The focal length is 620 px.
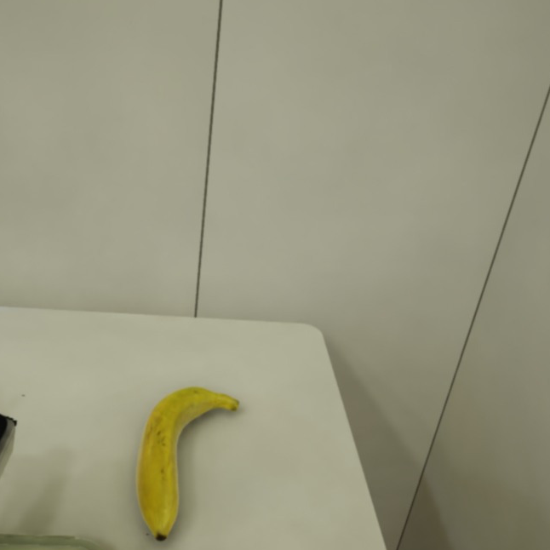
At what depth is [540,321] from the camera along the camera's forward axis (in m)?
0.740

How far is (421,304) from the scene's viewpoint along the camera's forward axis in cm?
91.1

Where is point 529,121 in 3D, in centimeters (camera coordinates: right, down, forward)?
(32.4, -19.5, 79.5)

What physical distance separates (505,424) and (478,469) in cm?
10.3

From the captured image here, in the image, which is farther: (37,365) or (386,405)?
(386,405)

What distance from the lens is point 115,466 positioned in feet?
1.988

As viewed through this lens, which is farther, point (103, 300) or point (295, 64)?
point (103, 300)

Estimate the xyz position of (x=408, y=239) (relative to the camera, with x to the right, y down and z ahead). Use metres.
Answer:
(0.183, -0.048, 0.856)

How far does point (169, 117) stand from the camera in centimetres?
73.3

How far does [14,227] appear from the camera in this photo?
2.533 ft

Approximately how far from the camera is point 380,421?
39.88 inches

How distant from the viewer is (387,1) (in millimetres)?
703

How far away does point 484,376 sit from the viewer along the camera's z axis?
2.873 ft

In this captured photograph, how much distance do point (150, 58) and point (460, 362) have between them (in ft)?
2.083

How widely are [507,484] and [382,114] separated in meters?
0.484

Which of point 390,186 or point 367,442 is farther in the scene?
point 367,442

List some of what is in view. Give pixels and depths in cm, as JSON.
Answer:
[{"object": "yellow banana", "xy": [154, 502], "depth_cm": 53.6}]

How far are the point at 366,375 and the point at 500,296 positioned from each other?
0.772ft
